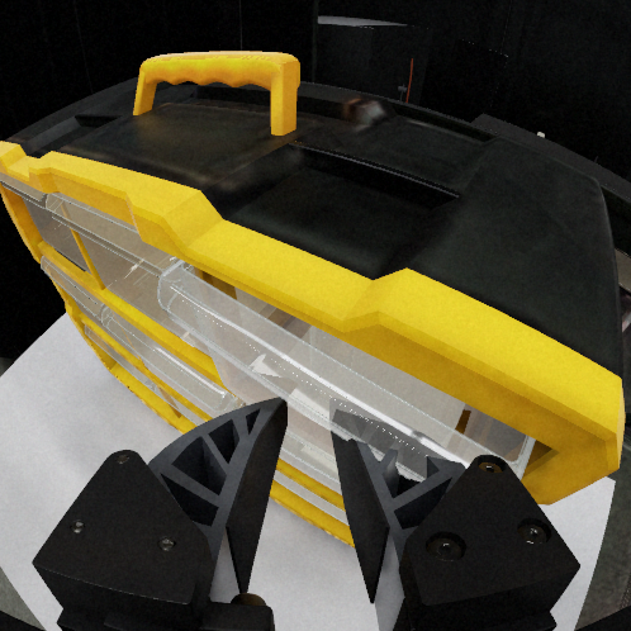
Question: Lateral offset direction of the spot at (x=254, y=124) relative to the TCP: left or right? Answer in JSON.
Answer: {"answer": "left"}

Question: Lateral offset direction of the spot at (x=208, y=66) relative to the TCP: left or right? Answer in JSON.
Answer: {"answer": "left"}

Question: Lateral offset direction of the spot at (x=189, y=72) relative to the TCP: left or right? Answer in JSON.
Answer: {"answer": "left"}

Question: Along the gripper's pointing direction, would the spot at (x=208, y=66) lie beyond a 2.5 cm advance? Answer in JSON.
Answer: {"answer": true}

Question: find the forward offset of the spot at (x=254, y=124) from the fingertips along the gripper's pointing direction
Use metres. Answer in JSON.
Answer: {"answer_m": 0.056}

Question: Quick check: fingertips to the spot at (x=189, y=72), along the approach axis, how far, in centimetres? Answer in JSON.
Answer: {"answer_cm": 6.1}

